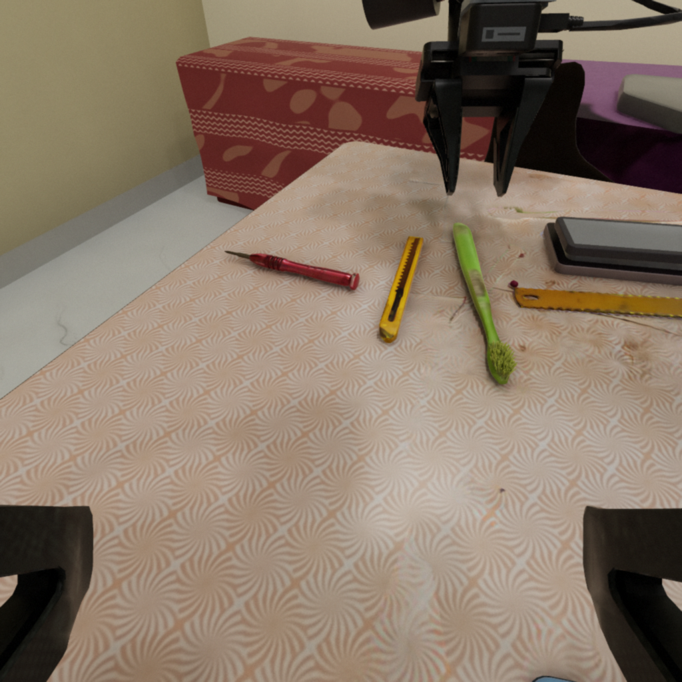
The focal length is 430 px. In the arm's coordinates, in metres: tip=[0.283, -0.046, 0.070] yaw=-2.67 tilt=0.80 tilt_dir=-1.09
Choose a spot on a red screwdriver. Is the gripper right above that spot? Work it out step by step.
Red screwdriver: pixel (353, 281)
Spot straight below the gripper: (340, 678)
Offset right in the image ≈ 0.011 m
Offset up in the image ≈ 0.240 m
Image right, in the arm's axes = (cos(yaw), sin(yaw)) = (cos(-2.67), sin(-2.67)) = (-0.891, -0.454)
Image up, in the arm's axes = (-sin(yaw), cos(yaw)) = (0.454, -0.891)
Move = offset right × image right + offset up × image up = 0.011 × (-0.891, -0.454) + 0.240 × (0.454, -0.891) = (0.099, -0.219) m
Goal = tip + move = (0.283, -0.046) + (0.099, -0.219) = (0.382, -0.265) m
Distance to move = √(0.099² + (-0.219)²) = 0.240 m
Lined up (within 0.02 m)? 0.240 ≥ 0.02, so no
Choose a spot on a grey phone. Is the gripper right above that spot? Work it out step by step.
Grey phone: pixel (655, 243)
Spot straight below the gripper: (340, 678)
Offset right in the image ≈ 0.247 m
Offset up in the image ≈ 0.266 m
Image right, in the arm's axes = (cos(yaw), sin(yaw)) = (cos(-2.67), sin(-2.67)) = (-0.891, -0.454)
Image up, in the arm's axes = (-sin(yaw), cos(yaw)) = (0.454, -0.891)
Move = offset right × image right + offset up × image up = 0.247 × (-0.891, -0.454) + 0.266 × (0.454, -0.891) = (-0.099, -0.349) m
Goal = tip + move = (0.283, -0.046) + (-0.099, -0.349) = (0.184, -0.395) m
Distance to move = √((-0.099)² + (-0.349)²) = 0.363 m
Lined up (within 0.02 m)? 0.363 ≥ 0.02, so no
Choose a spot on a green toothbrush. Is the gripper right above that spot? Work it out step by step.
Green toothbrush: pixel (501, 355)
Spot straight below the gripper: (340, 678)
Offset right in the image ≈ 0.100 m
Offset up in the image ≈ 0.156 m
Image right, in the arm's axes = (cos(yaw), sin(yaw)) = (cos(-2.67), sin(-2.67)) = (-0.891, -0.454)
Image up, in the arm's axes = (-sin(yaw), cos(yaw)) = (0.454, -0.891)
Move = offset right × image right + offset up × image up = 0.100 × (-0.891, -0.454) + 0.156 × (0.454, -0.891) = (-0.018, -0.184) m
Goal = tip + move = (0.283, -0.046) + (-0.018, -0.184) = (0.265, -0.230) m
Distance to move = √((-0.018)² + (-0.184)²) = 0.185 m
Lined up (within 0.02 m)? 0.185 ≥ 0.02, so no
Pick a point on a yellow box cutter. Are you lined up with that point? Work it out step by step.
Yellow box cutter: pixel (397, 313)
Spot straight below the gripper: (340, 678)
Offset right in the image ≈ 0.041 m
Offset up in the image ≈ 0.204 m
Image right, in the arm's axes = (cos(yaw), sin(yaw)) = (cos(-2.67), sin(-2.67)) = (-0.891, -0.454)
Image up, in the arm's axes = (-sin(yaw), cos(yaw)) = (0.454, -0.891)
Move = offset right × image right + offset up × image up = 0.041 × (-0.891, -0.454) + 0.204 × (0.454, -0.891) = (0.056, -0.200) m
Goal = tip + move = (0.283, -0.046) + (0.056, -0.200) = (0.339, -0.246) m
Distance to move = √(0.056² + (-0.200)²) = 0.208 m
Lined up (within 0.02 m)? 0.208 ≥ 0.02, so no
